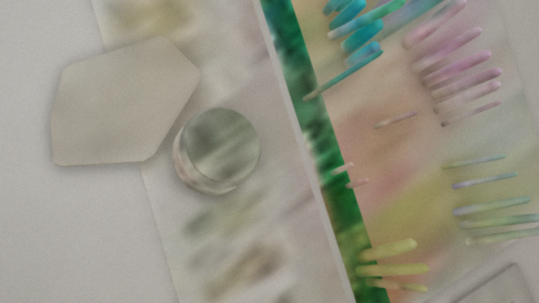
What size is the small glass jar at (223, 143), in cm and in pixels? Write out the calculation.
Real size ≈ 6.1 cm
Endpoints: (183, 184), (248, 119)
Apparent size = √((248 − 183)² + (184 − 119)²) = 92 px
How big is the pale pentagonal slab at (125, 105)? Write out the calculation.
Real size ≈ 8.1 cm
Endpoints: (122, 47), (129, 162)
Apparent size = √((129 − 122)² + (162 − 47)²) = 115 px
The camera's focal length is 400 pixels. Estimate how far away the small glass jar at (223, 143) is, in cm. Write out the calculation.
Depth = focal length × real size ÷ apparent size = 400 × 6.1 ÷ 92 = 26.5 cm
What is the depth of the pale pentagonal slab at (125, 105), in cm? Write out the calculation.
Depth = focal length × real size ÷ apparent size = 400 × 8.1 ÷ 115 = 28.2 cm
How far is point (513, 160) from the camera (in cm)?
41.6
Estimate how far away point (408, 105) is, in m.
0.372
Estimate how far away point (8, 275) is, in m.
0.226
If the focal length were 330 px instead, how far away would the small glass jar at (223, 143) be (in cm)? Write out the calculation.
Depth = focal length × real size ÷ apparent size = 330 × 6.1 ÷ 92 = 21.9 cm
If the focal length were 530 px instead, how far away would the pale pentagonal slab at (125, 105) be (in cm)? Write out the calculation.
Depth = focal length × real size ÷ apparent size = 530 × 8.1 ÷ 115 = 37.3 cm
